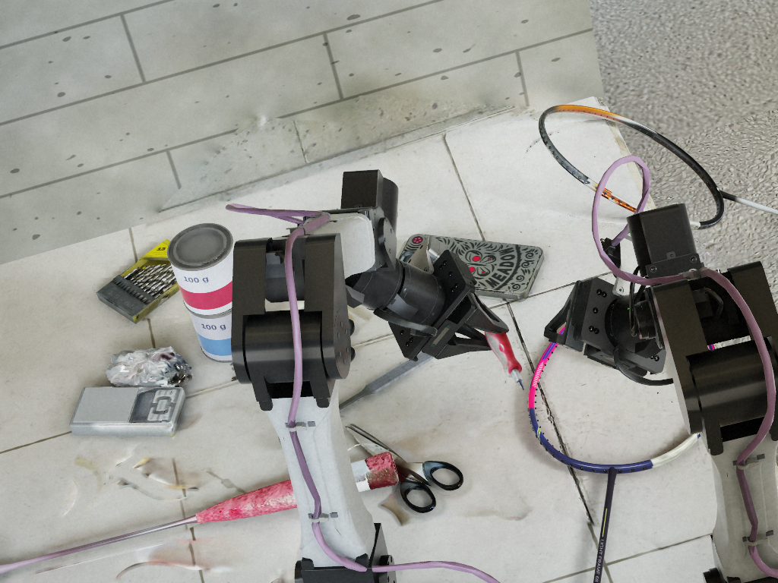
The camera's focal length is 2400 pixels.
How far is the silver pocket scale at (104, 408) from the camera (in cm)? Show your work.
Real size ≈ 11.9 cm
Opposite edges: (74, 411), (181, 412)
Size in pixels = √((181 - 74)² + (412 - 411)²) = 107 px
Depth = focal length · real size / size in pixels = 2400 · 11.9 / 107 = 266.9 cm
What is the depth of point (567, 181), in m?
2.76
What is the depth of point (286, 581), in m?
2.41
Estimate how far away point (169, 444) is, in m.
2.58
